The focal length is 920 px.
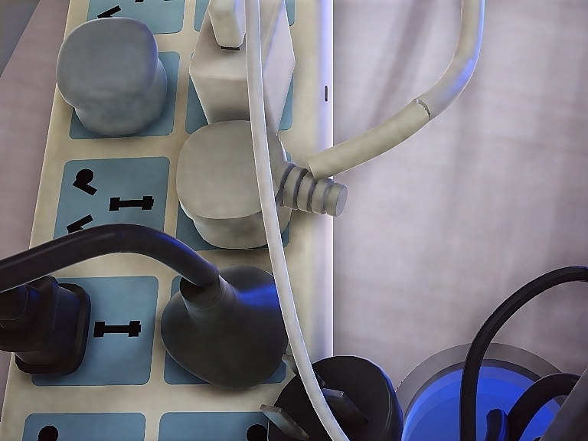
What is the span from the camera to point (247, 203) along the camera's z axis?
25.7 centimetres

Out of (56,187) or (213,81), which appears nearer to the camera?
(213,81)

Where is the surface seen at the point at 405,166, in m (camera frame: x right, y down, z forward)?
(0.039, -0.019, 0.324)

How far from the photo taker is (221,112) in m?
0.279

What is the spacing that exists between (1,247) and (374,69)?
150 millimetres

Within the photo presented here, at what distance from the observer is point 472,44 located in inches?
11.71

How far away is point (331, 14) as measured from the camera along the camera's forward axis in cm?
33.7

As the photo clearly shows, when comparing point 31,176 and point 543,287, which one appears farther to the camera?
point 31,176

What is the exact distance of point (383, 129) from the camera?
0.258 meters

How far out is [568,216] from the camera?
12.13 inches

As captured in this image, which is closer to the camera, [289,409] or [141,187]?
[289,409]

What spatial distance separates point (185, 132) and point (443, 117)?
0.095 metres

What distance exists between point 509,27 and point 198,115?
0.413ft

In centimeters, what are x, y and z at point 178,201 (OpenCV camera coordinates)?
(-3.6, -0.6, 28.9)

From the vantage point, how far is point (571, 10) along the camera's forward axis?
13.62 inches

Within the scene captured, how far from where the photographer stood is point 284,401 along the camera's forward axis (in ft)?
0.790

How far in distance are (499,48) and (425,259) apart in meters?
0.090
